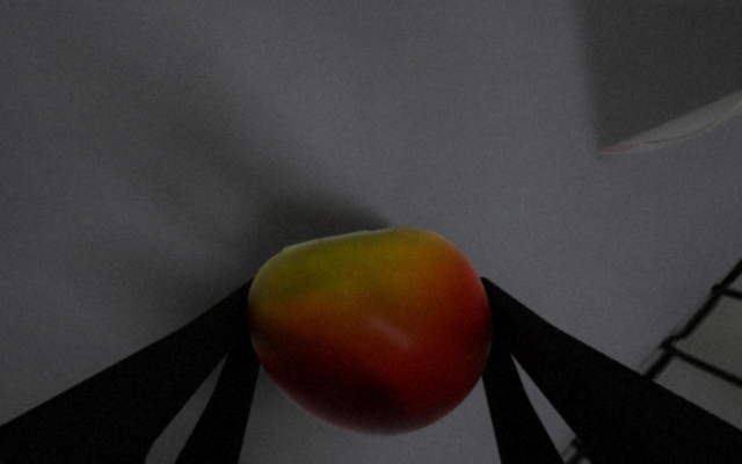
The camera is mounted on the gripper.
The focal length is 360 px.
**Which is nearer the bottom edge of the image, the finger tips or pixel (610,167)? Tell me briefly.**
The finger tips are closer to the bottom edge than pixel (610,167).

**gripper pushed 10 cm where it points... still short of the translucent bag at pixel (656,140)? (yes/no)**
no

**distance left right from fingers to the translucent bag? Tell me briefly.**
Just about 13.3 cm right.

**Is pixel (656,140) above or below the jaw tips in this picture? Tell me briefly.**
Pixel (656,140) appears above the jaw tips in the picture.

